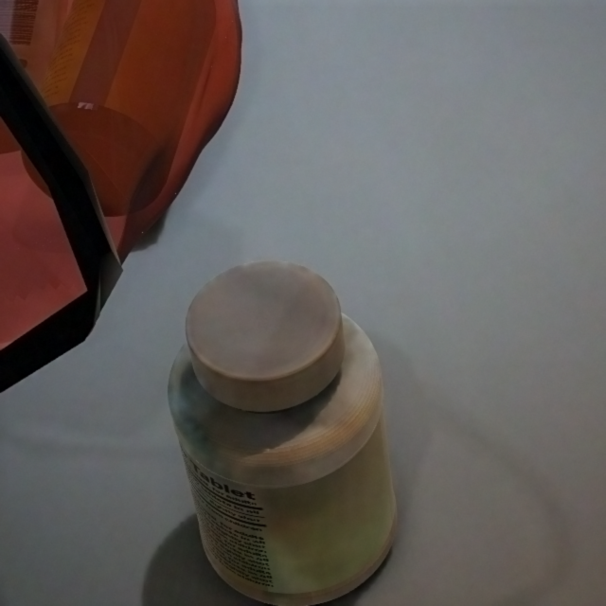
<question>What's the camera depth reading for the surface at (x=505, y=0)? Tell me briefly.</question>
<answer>Around 0.716 metres.</answer>
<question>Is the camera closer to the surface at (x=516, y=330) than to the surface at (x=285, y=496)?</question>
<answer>No.</answer>
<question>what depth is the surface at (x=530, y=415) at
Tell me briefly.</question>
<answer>Around 0.598 metres.</answer>
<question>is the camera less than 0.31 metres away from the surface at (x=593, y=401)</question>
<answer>No.</answer>
